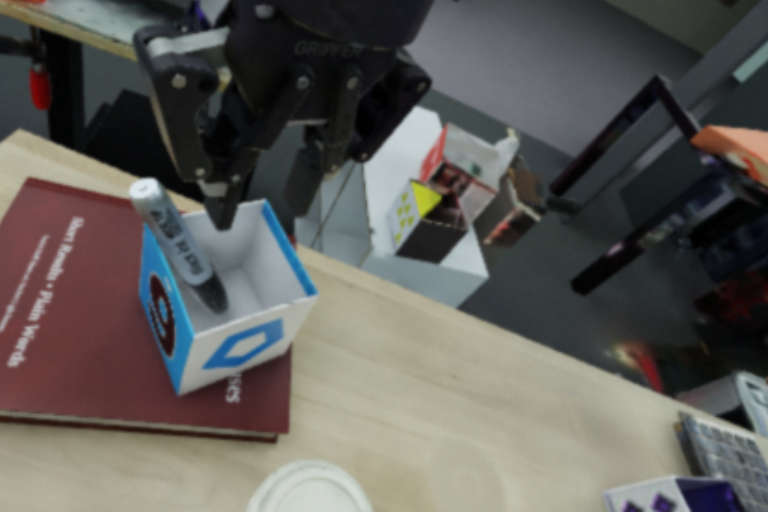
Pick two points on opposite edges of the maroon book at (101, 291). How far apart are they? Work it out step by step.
Real span ≈ 19.7 cm
Edges: (91, 430), (109, 194)
Span in the image = √((109 - 91)² + (430 - 194)²) = 237 px
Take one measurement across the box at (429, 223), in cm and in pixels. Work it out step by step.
Real span ≈ 17.6 cm
Edges: (388, 212), (466, 233)
Span in the image = √((466 - 388)² + (233 - 212)²) = 81 px
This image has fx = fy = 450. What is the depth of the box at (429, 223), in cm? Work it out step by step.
Distance from the camera = focal length · real span / span in the image = 450 · 17.6 / 81 = 97.8 cm
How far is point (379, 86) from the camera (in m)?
0.243
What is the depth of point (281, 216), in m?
1.766
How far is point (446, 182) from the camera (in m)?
1.038
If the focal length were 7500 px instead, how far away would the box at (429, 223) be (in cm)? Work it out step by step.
Distance from the camera = focal length · real span / span in the image = 7500 · 17.6 / 81 = 1629.6 cm
